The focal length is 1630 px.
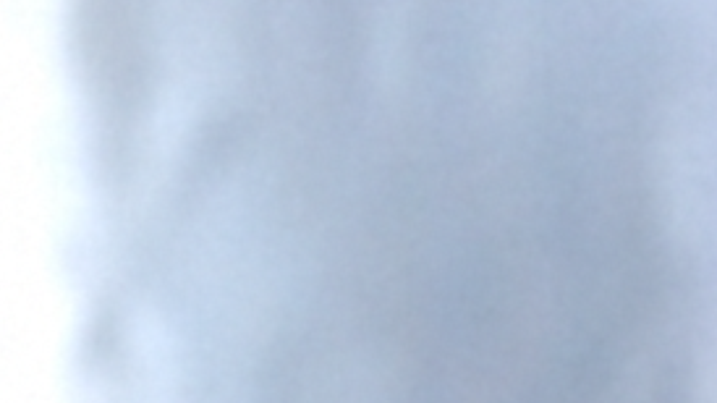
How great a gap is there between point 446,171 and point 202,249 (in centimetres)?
1.5

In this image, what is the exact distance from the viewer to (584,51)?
94 mm

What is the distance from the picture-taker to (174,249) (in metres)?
0.095

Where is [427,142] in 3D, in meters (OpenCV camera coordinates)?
(0.004, -0.003, 0.094)

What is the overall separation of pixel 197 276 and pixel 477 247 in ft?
0.054

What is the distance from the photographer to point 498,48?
3.69 inches

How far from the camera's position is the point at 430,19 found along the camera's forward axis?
0.093m

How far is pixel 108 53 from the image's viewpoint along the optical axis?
93mm

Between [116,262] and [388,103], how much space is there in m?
0.018

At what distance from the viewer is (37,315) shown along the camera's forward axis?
96mm

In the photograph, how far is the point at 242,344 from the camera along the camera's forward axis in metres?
0.096

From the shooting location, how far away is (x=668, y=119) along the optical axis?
94 millimetres

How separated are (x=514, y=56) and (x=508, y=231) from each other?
0.40 inches

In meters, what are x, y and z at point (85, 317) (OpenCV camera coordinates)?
(-0.016, 0.007, 0.096)

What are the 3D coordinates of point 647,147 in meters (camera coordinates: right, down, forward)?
(0.017, -0.003, 0.095)

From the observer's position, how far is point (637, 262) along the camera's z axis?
9.6 cm
